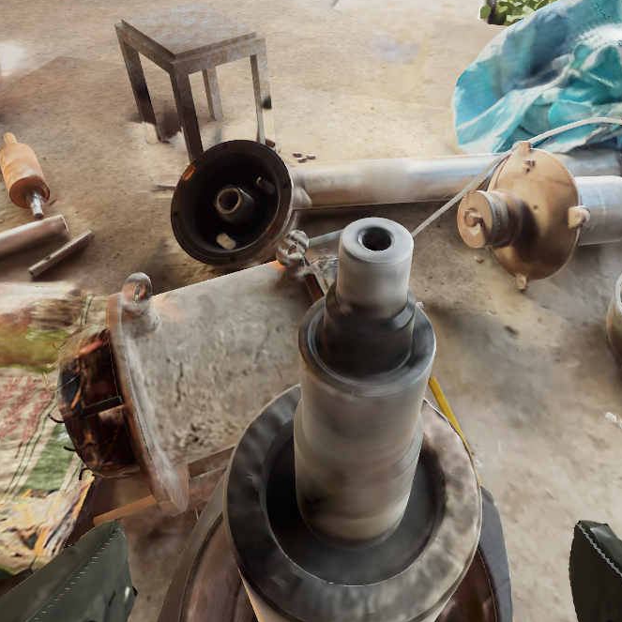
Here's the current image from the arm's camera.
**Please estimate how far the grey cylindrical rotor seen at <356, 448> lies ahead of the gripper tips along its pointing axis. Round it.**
5 centimeters

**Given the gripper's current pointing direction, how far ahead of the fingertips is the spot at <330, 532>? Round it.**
7 centimeters

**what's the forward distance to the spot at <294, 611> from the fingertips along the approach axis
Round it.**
5 centimeters

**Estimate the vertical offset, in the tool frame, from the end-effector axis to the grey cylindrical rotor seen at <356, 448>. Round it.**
down: 2 centimeters

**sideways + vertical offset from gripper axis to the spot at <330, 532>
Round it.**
left: 1 centimeter, down: 7 centimeters

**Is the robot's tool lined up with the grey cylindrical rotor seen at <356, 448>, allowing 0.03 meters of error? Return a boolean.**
true

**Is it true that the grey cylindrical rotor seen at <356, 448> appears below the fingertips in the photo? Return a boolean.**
false

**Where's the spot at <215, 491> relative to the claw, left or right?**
left

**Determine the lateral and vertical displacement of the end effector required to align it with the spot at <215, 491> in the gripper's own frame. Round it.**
left: 10 centimeters, down: 21 centimeters

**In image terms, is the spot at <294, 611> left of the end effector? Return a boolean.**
true

